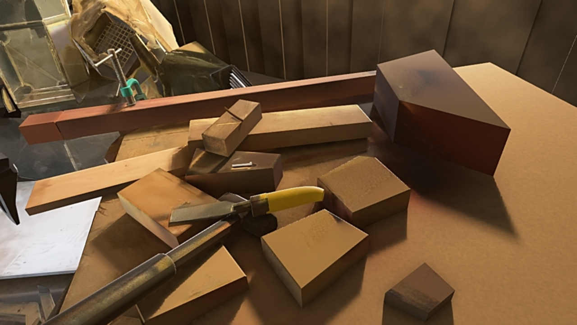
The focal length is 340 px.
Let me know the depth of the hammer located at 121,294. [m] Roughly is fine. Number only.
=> 0.32
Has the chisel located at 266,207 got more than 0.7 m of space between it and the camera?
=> No.
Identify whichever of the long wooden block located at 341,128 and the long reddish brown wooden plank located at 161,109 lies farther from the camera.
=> long reddish brown wooden plank
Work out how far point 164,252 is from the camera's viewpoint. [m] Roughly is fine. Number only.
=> 0.47
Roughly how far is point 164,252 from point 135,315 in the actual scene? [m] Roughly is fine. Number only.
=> 0.09
